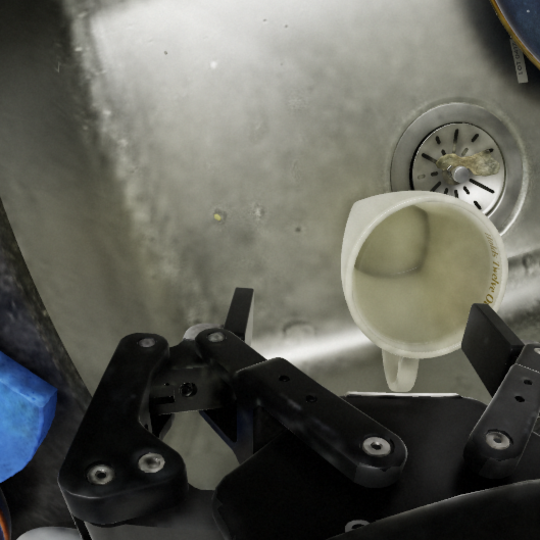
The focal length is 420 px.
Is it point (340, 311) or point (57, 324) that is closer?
point (57, 324)

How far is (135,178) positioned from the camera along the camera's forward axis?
11.84 inches

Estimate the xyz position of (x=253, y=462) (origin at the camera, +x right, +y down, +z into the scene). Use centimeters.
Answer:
(-0.3, 3.7, 7.5)

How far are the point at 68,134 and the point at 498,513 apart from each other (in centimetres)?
29.5

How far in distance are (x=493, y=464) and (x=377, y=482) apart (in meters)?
0.02

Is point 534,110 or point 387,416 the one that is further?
point 534,110

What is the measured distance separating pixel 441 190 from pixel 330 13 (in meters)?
0.17

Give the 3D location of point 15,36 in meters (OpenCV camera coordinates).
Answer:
(-0.161, -0.144, 0.200)

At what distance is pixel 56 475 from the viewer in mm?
231

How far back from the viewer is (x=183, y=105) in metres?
0.29

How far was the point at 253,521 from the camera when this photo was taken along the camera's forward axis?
0.202 feet

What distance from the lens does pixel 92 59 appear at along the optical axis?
0.877ft

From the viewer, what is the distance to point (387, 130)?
28.8 cm

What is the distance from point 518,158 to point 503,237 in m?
0.07

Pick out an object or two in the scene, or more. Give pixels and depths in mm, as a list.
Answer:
- beige mug (386, 249): 212 mm

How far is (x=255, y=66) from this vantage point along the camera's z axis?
275mm

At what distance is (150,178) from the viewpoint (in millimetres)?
304

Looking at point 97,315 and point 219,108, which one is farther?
point 219,108
